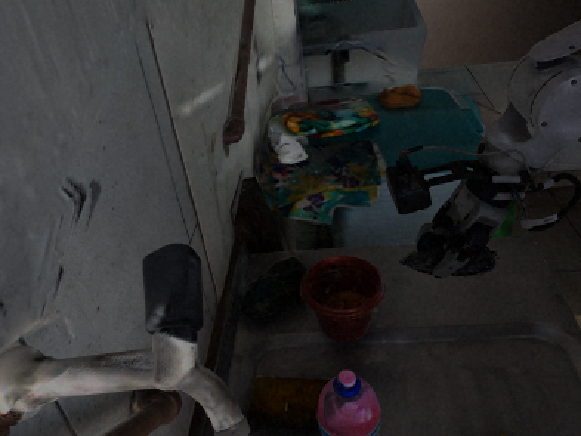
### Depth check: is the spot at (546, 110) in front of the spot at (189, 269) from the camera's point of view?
No.

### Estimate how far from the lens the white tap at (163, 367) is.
23.2cm.

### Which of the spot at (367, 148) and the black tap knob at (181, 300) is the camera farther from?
The spot at (367, 148).

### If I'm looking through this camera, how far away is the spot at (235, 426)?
23.2cm.

